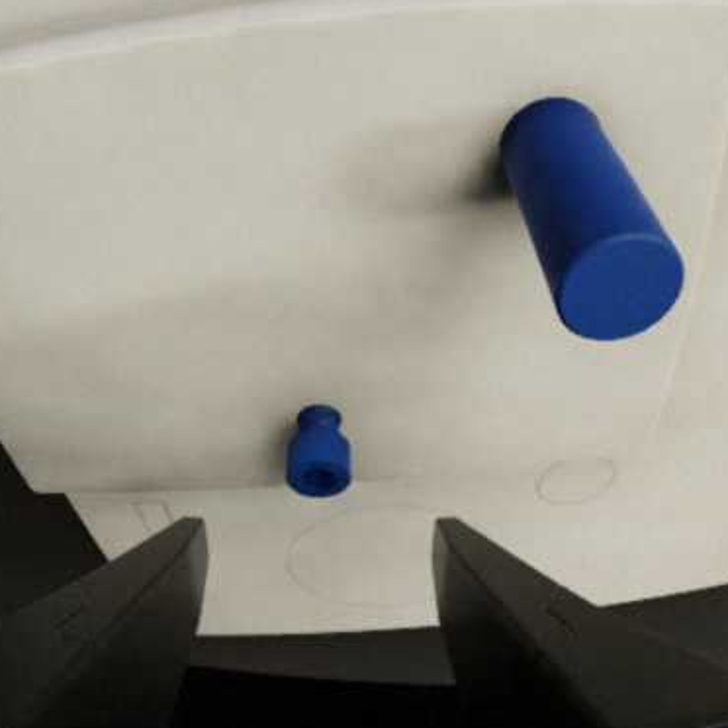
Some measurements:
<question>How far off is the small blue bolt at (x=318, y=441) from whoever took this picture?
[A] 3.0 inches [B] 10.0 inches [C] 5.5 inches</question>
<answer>C</answer>
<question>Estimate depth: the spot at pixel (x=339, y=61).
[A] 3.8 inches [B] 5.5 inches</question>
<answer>A</answer>
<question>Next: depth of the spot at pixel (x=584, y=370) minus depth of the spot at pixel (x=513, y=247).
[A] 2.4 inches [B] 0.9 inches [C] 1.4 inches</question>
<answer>B</answer>
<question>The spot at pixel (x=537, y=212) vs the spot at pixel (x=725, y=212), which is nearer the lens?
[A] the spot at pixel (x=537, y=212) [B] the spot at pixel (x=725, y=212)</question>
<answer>A</answer>
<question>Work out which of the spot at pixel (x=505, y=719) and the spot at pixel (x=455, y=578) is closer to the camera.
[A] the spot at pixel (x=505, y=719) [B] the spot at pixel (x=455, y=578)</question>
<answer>A</answer>
